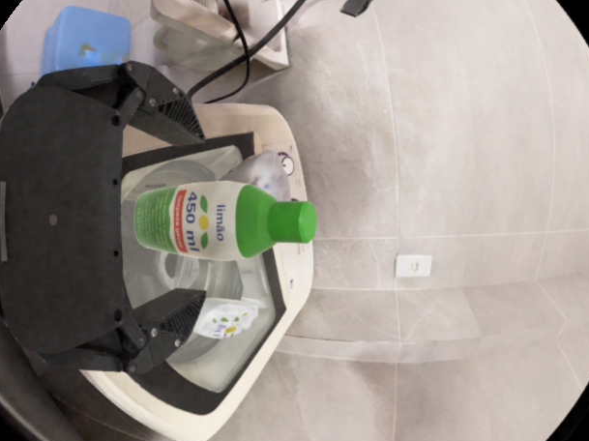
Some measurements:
The depth of the surface at (x=236, y=174) is 0.334 m.
From the lens, the crumpled white bag near (x=220, y=323) is about 0.318 m away.
The distance from the camera to the dark grey hose near (x=297, y=6) is 0.414 m.
Looking through the camera, the surface at (x=117, y=378) is about 0.205 m away.
From the camera's viewpoint, the closer of the black power cord near (x=249, y=71) and the cream washing machine near (x=294, y=272) is the black power cord.
Of the surface at (x=191, y=96) and the surface at (x=306, y=249), the one in front from the camera's view is the surface at (x=191, y=96).
Between the surface at (x=519, y=158) and the surface at (x=378, y=421), the nearer to the camera turns out to be the surface at (x=378, y=421).
The camera depth at the surface at (x=178, y=34) is 0.444 m.
